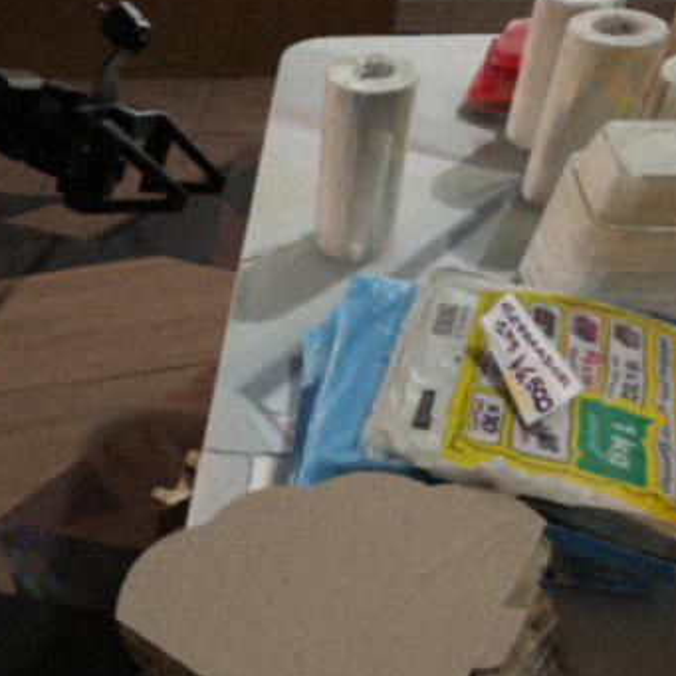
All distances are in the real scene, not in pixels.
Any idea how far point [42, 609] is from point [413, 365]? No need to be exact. about 74 cm
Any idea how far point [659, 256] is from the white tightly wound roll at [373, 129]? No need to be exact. about 29 cm
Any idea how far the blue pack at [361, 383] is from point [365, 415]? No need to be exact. about 4 cm
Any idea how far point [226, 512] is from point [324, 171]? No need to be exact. about 46 cm
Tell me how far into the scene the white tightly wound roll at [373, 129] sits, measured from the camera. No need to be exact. about 81 cm
